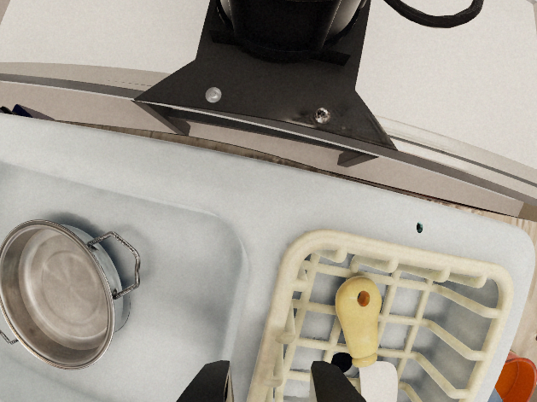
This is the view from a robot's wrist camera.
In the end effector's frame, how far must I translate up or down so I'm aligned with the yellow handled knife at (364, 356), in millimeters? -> 17 millimeters down.
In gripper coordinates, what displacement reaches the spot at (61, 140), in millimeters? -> 105 millimeters to the left, 108 millimeters up, 19 millimeters forward.
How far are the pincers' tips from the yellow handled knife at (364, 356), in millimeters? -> 77 millimeters.
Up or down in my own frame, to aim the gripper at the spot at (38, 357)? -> Down.
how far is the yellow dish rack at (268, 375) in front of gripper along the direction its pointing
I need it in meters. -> 0.013 meters.
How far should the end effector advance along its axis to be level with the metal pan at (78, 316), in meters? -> 0.070 meters.
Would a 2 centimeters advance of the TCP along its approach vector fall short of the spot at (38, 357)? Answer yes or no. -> Yes.
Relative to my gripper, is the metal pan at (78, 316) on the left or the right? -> Left.
